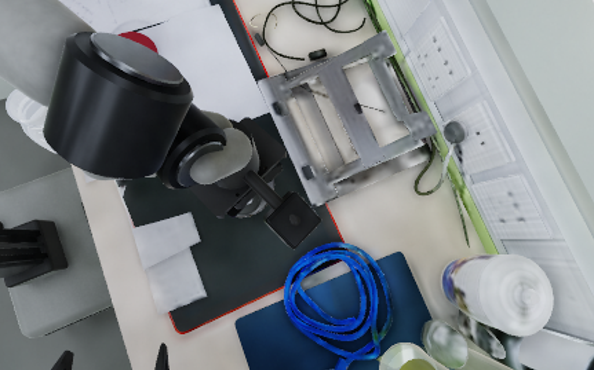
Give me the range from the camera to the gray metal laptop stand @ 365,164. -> 49.1 cm
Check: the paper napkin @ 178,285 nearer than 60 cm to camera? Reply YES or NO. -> YES
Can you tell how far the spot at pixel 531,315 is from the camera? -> 40.0 cm
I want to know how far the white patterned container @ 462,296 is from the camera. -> 44.0 cm
